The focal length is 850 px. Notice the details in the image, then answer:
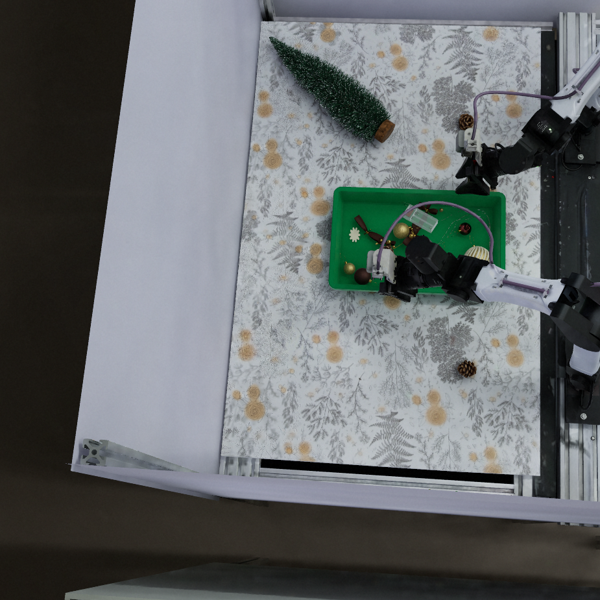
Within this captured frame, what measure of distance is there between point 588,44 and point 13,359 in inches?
77.45

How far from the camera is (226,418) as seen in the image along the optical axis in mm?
1913

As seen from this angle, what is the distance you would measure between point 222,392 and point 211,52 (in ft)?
2.442

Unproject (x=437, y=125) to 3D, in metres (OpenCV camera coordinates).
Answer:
(0.335, -0.425, 2.067)

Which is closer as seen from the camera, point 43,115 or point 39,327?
point 39,327

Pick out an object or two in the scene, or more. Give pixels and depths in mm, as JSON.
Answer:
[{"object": "clear plastic case", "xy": [420, 220], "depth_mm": 1980}]

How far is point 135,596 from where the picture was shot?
0.957m

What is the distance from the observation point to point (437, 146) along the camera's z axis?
6.733 feet

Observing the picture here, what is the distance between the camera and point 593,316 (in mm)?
1499

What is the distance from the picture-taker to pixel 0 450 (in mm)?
2703

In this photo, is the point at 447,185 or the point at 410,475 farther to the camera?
the point at 447,185

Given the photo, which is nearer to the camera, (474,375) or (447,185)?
(474,375)

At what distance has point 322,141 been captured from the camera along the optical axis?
6.815ft

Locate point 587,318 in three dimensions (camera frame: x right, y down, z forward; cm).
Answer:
(51.0, 3.3, 150.1)

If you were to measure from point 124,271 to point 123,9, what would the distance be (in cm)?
225.0

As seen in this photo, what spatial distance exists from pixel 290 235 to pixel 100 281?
1.008m

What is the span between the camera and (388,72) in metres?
2.114

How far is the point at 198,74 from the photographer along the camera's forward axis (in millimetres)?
1522
